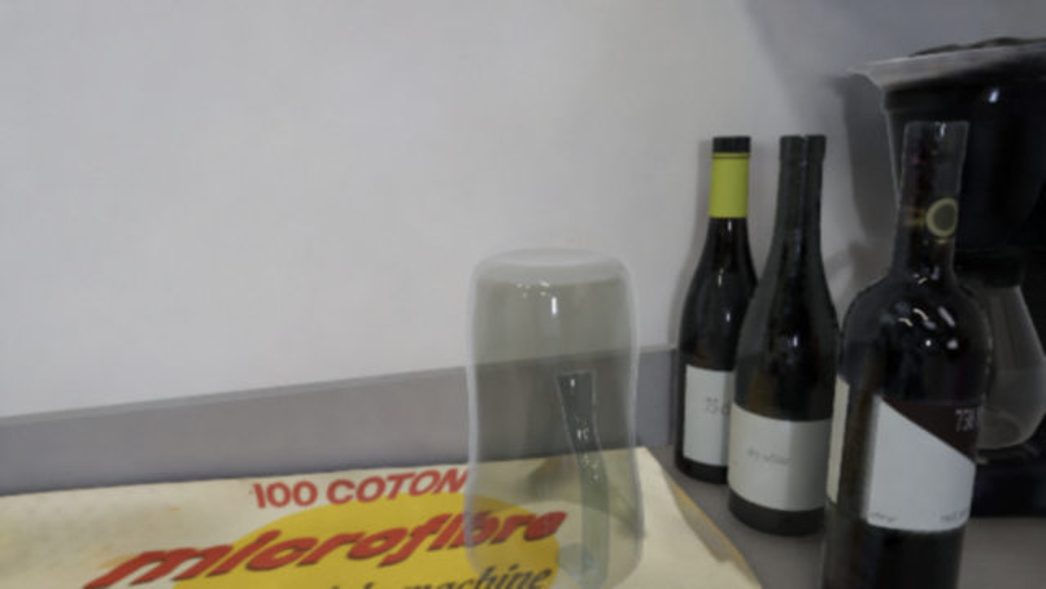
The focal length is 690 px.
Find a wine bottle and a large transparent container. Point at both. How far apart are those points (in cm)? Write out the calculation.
Wine bottle: at (927, 396), depth ≈ 35.6 cm
Large transparent container: at (531, 419), depth ≈ 42.3 cm
Difference across the image ≈ 20.5 cm
Depth difference = 42.3 - 35.6 = 6.7 cm
Distance = √(difference across the image² + depth difference²) = √(20.5² + 6.7²) = 21.6 cm
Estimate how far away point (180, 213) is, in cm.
52.9
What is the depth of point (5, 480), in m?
0.51
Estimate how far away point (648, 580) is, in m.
0.46
